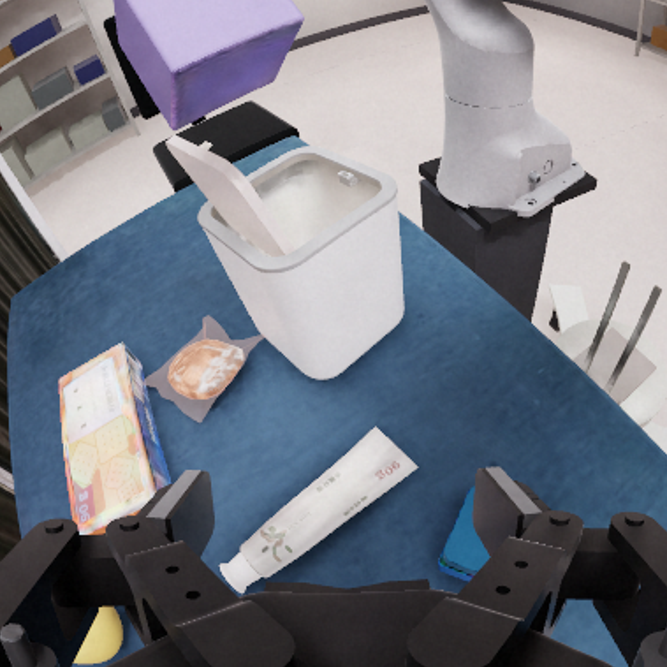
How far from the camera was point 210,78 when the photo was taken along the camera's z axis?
0.19 metres

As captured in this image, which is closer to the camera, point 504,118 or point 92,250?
point 504,118

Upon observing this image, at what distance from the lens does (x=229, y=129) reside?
1473 mm

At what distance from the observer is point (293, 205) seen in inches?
18.38

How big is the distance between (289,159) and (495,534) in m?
0.39

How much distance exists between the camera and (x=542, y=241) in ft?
2.07

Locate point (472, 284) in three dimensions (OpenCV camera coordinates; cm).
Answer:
(15.5, -5.6, 49.8)

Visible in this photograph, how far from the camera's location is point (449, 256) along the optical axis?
20.94 inches

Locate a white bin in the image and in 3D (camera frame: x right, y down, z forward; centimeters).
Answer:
(300, 206), at (-3.6, -13.4, 47.4)

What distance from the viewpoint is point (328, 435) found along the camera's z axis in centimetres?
41.9

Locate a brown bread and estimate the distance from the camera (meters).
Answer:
[205,361], 0.467 meters

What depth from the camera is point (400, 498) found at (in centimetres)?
36.8

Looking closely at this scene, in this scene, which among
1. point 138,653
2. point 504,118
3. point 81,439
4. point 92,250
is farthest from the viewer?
point 92,250

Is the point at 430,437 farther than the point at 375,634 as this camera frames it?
Yes

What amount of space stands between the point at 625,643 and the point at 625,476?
1.082 ft

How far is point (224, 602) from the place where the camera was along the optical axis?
6.2cm

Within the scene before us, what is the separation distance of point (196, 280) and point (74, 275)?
0.26m

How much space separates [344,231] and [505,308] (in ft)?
0.74

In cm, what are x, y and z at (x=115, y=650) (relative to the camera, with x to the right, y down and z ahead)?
(-19.0, 26.6, 29.8)

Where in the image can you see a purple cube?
(236,16)
